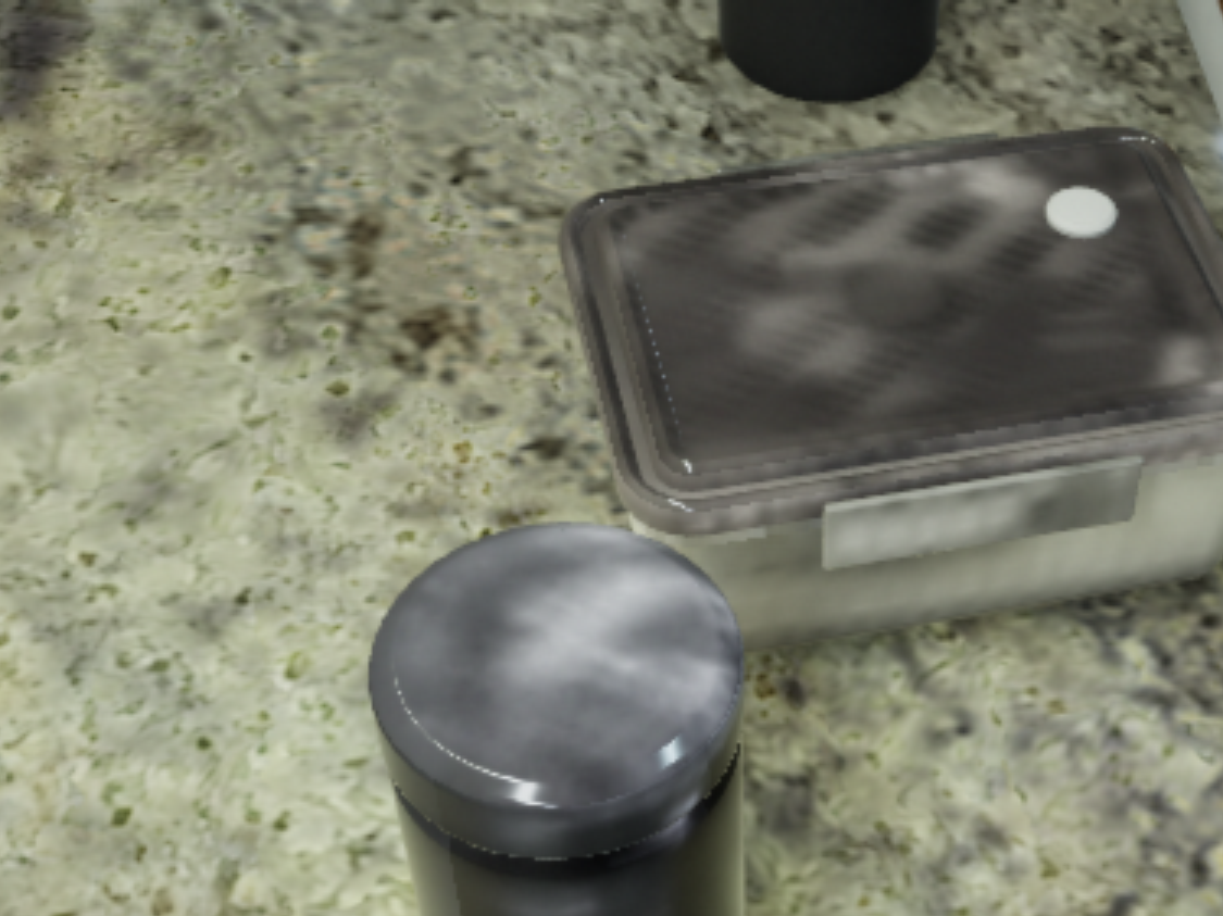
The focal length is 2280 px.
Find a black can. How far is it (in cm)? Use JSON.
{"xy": [526, 735], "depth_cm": 39.2}
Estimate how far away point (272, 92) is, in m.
0.712
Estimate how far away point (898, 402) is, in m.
0.533
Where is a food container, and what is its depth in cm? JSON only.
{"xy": [823, 324], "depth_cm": 54.9}
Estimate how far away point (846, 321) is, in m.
0.550
